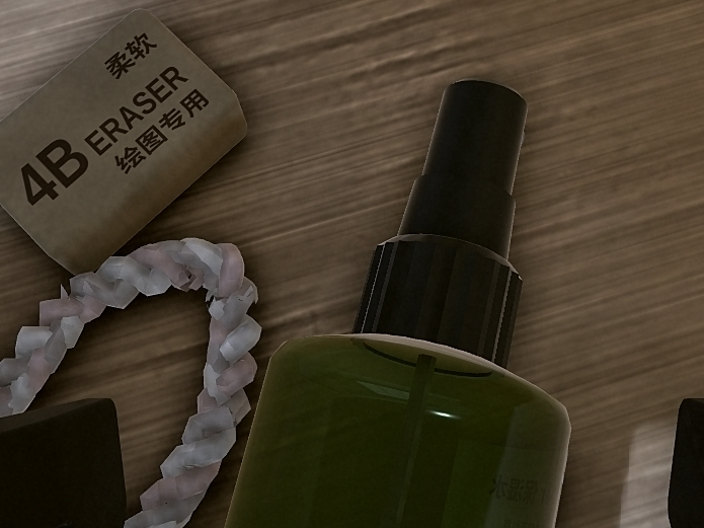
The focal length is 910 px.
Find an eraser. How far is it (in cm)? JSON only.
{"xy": [130, 155], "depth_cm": 14.2}
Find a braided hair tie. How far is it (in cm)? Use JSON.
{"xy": [230, 306], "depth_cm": 14.2}
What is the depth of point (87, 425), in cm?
8.6
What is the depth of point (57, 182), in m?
0.141
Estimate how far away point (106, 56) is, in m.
0.146
